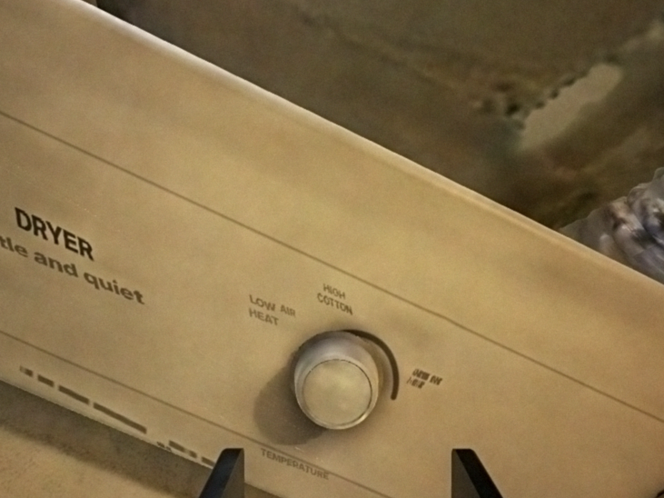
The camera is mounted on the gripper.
From where the picture was taken, the point at [186, 378] is about 172mm away.
The point at [121, 184] is at a depth of 165mm.
The depth of the point at [181, 425] is 173mm.
The point at [644, 480] is at a depth of 178mm.
Seen from the camera, the point at [259, 116] lies at a depth of 163mm.
